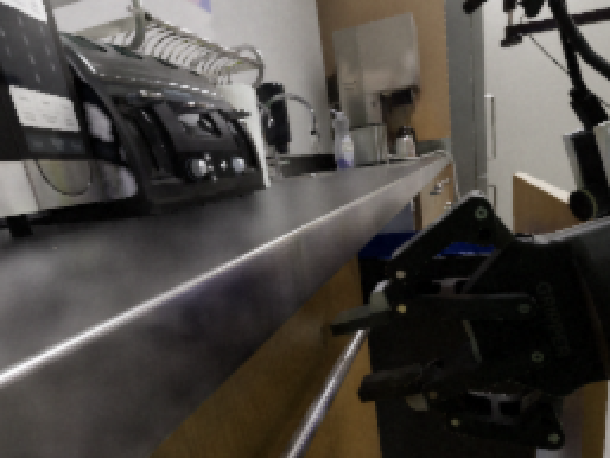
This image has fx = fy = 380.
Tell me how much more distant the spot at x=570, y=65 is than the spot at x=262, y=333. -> About 6.2 centimetres.
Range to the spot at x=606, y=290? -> About 13.5 centimetres.
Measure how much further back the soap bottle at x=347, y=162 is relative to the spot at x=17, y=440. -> About 176.3 centimetres.
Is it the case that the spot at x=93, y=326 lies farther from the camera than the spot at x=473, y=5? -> No.
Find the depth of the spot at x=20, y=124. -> About 33.0 centimetres.
